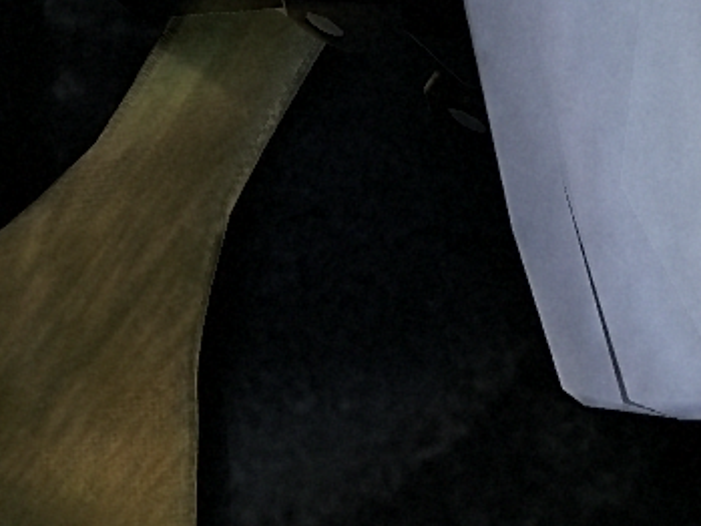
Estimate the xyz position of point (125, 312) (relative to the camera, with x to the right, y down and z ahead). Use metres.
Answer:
(-0.027, 0.006, 0.401)

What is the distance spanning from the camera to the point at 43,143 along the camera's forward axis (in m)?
0.417

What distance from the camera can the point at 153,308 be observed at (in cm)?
40.1

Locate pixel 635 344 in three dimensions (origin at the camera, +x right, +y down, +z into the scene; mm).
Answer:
(18, 5, 207)

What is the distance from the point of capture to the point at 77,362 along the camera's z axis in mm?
398

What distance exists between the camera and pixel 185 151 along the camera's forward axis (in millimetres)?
409

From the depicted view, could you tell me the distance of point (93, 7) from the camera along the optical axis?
42.4cm

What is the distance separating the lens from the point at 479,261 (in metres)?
0.411

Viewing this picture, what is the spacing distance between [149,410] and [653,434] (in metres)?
0.061

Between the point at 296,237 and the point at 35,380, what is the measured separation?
3.8cm

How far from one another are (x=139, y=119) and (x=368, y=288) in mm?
35

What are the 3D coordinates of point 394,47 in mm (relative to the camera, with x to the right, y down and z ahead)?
(5, -24, 373)

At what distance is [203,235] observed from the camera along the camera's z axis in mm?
405

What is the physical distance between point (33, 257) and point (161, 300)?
0.016 metres

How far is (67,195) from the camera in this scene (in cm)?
40.6

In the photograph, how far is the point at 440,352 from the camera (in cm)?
40.7
